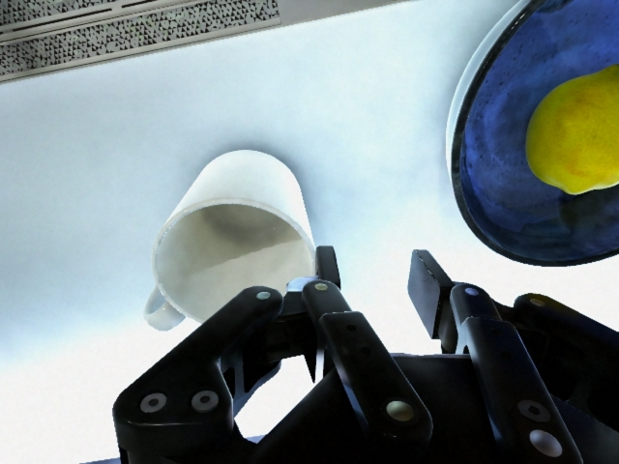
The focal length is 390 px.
### What's the range from the camera to pixel [366, 276]?
About 35.4 cm.

### Estimate depth: pixel [9, 149].
About 27.5 cm.

### Is the gap between the camera and pixel [182, 232] smaller than 40 cm? Write 1 for yes and 0 for no.
1

### Report the depth value at pixel [175, 213].
About 20.1 cm.

### Given pixel [270, 151] and pixel [375, 237], return the one farther from the camera.
Pixel [375, 237].

### How much distance separates the camera from pixel [408, 85]?
About 26.7 cm.

### Quick check: how far is pixel [366, 276] from pixel [408, 85]?
About 16.7 cm.

